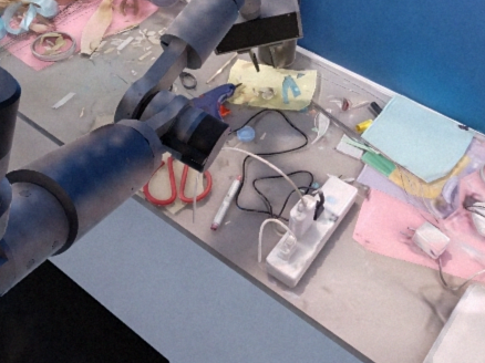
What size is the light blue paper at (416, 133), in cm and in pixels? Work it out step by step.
True span ≈ 17.2 cm
Edge pixels: (382, 111), (457, 161)
Apparent span = √((457 - 382)² + (161 - 111)²) = 90 px
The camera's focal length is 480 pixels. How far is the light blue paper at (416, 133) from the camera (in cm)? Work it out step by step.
Depth = focal length · true span / apparent span = 480 · 17.2 / 90 = 91.7 cm
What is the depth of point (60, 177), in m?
0.323
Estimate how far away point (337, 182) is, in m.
0.805
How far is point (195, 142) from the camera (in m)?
0.506
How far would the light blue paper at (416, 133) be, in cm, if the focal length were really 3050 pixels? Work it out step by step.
Depth = focal length · true span / apparent span = 3050 · 17.2 / 90 = 582.9 cm
